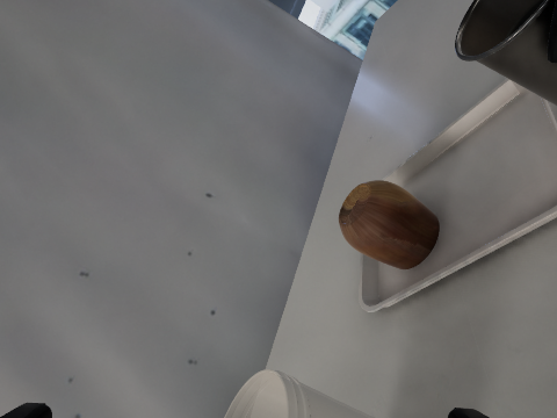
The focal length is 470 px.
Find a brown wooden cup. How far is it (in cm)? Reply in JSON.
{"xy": [398, 228], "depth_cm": 42.8}
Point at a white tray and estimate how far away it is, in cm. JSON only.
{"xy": [507, 151], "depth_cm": 42.2}
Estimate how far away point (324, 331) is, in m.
0.552
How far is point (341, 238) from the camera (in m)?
0.625
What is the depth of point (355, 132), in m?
0.757
